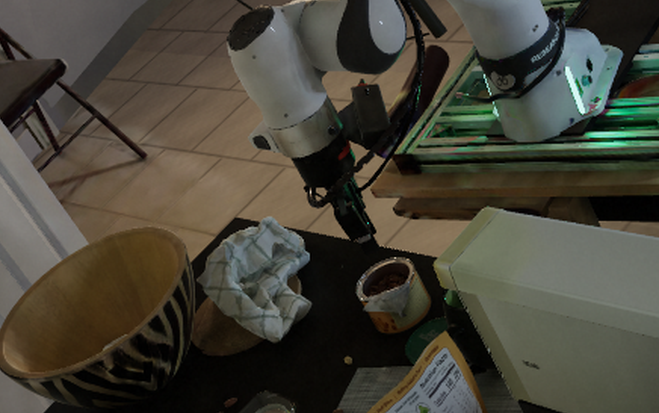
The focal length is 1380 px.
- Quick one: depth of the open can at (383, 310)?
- 1.82 m.
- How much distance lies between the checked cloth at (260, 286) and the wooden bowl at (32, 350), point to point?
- 0.35 m.
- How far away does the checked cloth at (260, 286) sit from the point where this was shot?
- 1.98 m.
